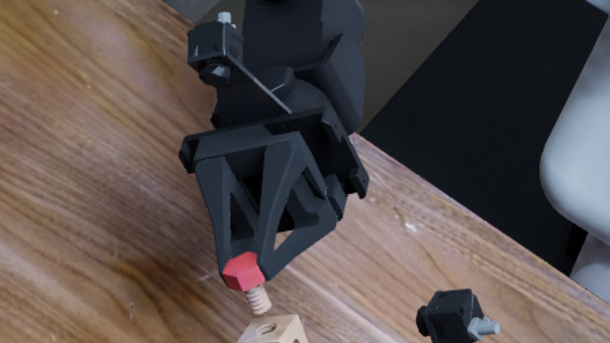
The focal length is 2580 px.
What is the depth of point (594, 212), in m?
1.954
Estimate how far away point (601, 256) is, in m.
2.005
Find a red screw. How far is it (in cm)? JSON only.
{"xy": [237, 274], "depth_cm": 149.1}
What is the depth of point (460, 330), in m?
1.437
